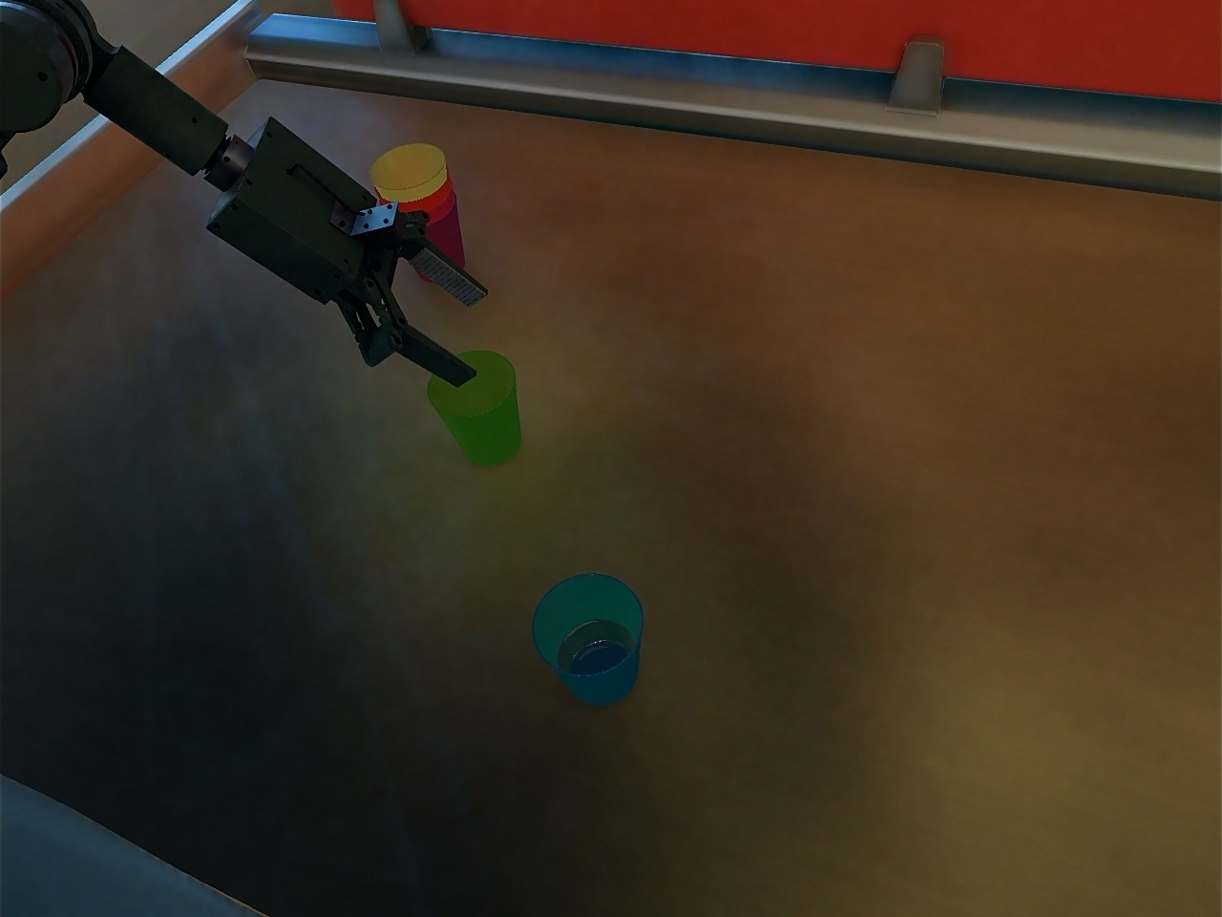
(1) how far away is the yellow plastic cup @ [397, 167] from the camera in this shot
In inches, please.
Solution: 35.3 inches.
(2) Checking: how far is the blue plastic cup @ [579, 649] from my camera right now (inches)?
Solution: 25.2 inches.
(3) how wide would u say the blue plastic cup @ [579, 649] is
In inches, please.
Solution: 3.0 inches.
